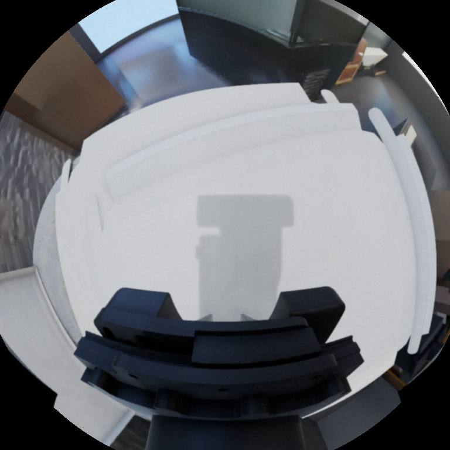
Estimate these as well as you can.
From the wrist cam's point of view, where is point (339, 122) relative to the gripper's aim, horizontally and vertically? Use a full sentence.
In the plane normal to the approach direction, the tool must move to align with point (339, 122) by 15.3 centimetres to the right and 20.3 centimetres up.

20 centimetres forward along the gripper axis — would that still leave it short of point (245, 115)? Write 1 for yes and 0 for no.
0

In the robot's wrist image, does the tool tip move up or down to aim at point (345, 231)? Use a full sentence.
In the camera picture, the vertical way to aim at point (345, 231) is up.

How far left or right should I steer the arm to line up with point (345, 231)? Use a full sentence.
The off-center distance of point (345, 231) from the gripper centerline is 13.7 centimetres to the right.

